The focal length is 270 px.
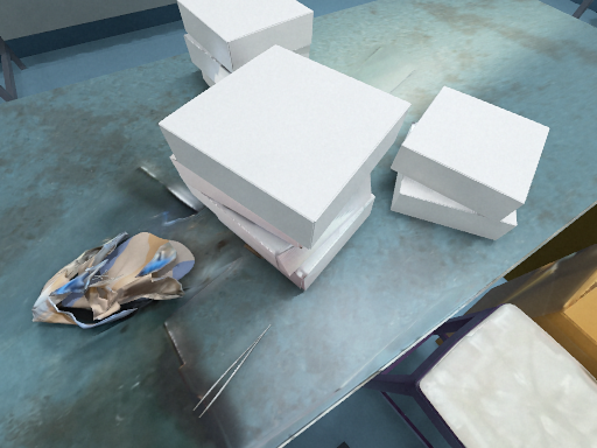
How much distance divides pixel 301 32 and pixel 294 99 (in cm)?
29.2

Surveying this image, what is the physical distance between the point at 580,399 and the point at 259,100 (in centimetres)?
75.9

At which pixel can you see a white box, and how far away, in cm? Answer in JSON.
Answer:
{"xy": [459, 132], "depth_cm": 38.8}

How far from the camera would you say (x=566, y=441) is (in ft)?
1.542

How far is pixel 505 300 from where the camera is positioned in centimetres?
87.8

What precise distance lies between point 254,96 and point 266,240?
0.145 metres

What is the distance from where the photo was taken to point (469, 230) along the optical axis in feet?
1.368

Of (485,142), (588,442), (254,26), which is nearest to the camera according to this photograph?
(485,142)

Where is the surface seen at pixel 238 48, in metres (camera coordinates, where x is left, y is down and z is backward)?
(0.091, -0.266, -0.408)

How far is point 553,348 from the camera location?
0.548m

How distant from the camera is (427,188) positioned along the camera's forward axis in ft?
1.319

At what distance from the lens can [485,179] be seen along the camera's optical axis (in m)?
0.347

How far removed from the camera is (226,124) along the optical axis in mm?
235

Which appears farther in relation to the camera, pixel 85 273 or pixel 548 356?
pixel 548 356

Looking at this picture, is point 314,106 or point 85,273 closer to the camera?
point 314,106

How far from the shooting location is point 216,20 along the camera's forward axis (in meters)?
0.420

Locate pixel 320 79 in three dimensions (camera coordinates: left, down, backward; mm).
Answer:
(-22, -145, -270)

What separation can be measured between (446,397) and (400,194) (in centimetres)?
39.9
